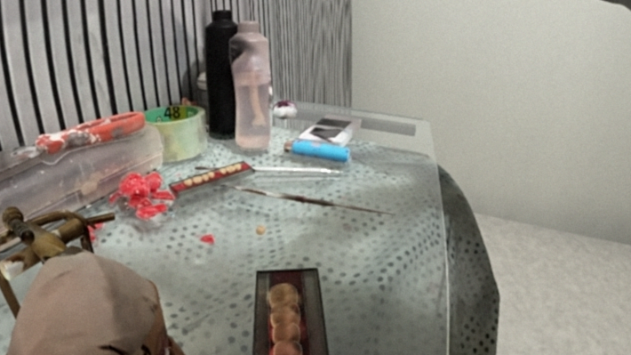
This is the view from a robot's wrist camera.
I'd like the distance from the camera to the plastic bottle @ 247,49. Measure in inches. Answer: roughly 14.2 in
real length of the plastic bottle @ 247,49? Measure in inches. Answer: roughly 6.1 in
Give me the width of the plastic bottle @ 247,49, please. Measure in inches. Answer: roughly 1.7 in
